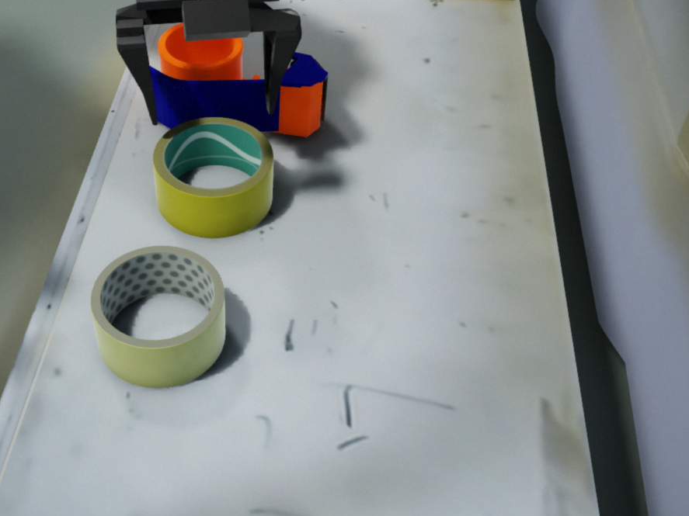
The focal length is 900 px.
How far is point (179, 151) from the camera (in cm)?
73.6
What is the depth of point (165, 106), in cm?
77.7
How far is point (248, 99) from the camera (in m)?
0.767
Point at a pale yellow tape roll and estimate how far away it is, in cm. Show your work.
Position in the image: (201, 287)
Edges: (157, 246), (157, 387)
Span in pixels = 387 - 246 = 141 px
Actual span ≈ 9.8 cm
Depth = focal length · actual span / span in pixels = 900 · 9.8 / 141 = 62.6 cm
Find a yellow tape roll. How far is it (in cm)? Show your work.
Position in the image: (183, 204)
Edges: (153, 177), (273, 177)
Span in pixels = 273 - 153 = 120 px
Actual span ≈ 9.2 cm
Depth = focal length · actual span / span in pixels = 900 · 9.2 / 120 = 69.0 cm
